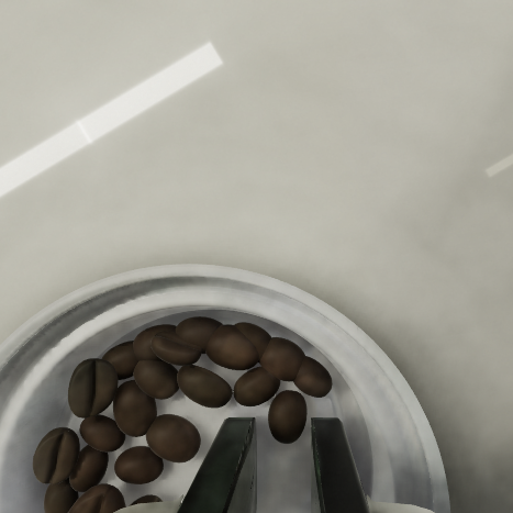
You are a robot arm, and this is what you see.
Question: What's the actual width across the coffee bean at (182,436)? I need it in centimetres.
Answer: 1 centimeter.

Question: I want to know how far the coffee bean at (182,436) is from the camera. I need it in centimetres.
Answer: 8 centimeters.

